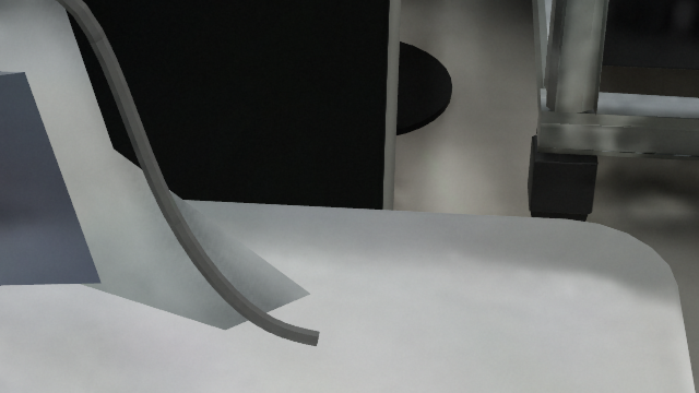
* **depth at the point at (514, 221):** 479 mm
* **real distance the point at (149, 98) to the point at (186, 158):** 55 mm
* **the point at (102, 47) z-depth:** 345 mm
* **camera-to-point at (186, 158) distance:** 1250 mm
* **measured distance the point at (102, 47) to the point at (585, 149):** 1521 mm
